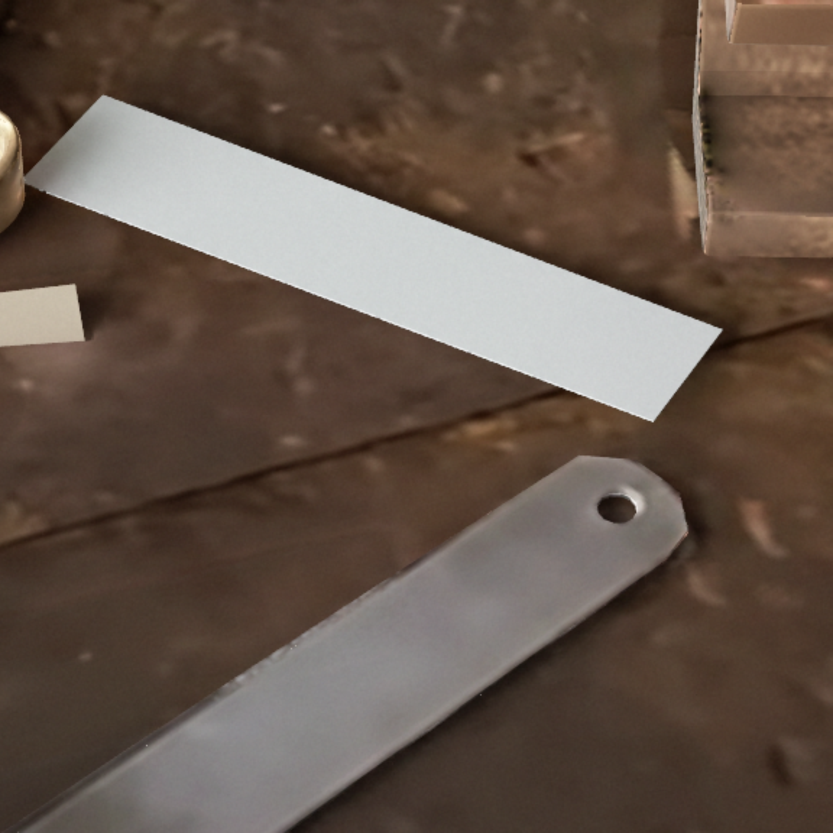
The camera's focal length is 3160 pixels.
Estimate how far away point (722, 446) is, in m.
0.492
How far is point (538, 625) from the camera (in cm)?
46.4
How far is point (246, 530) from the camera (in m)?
0.482
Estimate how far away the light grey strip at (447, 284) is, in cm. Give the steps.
True size ~ 11.6 cm
Edge pixels: (60, 138), (689, 375)
Apparent size = sqrt((689 - 60)**2 + (375 - 138)**2) = 672 px
Distance from the camera = focal length * true size / apparent size = 3160 * 11.6 / 672 = 54.5 cm
